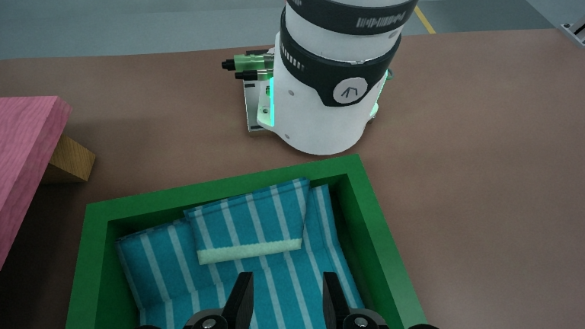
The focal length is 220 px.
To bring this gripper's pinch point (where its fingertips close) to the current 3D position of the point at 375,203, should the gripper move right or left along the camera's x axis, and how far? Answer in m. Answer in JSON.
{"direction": "right", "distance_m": 0.090}

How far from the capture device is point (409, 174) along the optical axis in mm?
326

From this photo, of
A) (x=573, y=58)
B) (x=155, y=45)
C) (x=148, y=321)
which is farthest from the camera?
(x=155, y=45)

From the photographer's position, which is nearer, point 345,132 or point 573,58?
point 345,132

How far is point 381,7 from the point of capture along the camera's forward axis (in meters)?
0.16

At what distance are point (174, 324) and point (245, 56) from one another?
1.061 feet

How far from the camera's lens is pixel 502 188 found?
324mm

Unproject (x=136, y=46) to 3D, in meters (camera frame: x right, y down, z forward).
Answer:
(-1.048, -0.792, 1.509)

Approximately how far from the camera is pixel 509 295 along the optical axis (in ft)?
0.86

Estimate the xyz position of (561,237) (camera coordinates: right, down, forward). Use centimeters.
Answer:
(35.3, 9.7, 29.5)

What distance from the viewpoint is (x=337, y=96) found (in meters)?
0.22

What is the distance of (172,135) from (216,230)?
0.19 metres

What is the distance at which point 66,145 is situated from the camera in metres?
0.27

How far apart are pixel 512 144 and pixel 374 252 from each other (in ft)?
1.08

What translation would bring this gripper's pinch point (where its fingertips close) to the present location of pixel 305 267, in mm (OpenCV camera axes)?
(17, 48, 131)

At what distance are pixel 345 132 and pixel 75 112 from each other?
0.41 meters

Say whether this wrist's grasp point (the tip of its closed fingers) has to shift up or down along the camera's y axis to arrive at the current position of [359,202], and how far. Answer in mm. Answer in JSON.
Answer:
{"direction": "up", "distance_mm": 28}

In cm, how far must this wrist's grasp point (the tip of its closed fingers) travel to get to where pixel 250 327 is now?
14.7

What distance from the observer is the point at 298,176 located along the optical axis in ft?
0.81

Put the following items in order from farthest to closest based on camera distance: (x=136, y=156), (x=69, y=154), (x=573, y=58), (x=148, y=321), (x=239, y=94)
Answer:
(x=573, y=58)
(x=239, y=94)
(x=136, y=156)
(x=69, y=154)
(x=148, y=321)

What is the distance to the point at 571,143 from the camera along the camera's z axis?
36.6 cm

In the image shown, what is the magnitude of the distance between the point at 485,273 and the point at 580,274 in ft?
0.40

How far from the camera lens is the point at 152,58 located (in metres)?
0.41

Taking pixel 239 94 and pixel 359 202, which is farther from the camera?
pixel 239 94

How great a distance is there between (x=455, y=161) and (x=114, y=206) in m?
0.44

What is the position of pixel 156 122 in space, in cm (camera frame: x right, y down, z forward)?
(-21.0, -6.5, 34.7)

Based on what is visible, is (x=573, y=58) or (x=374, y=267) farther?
(x=573, y=58)
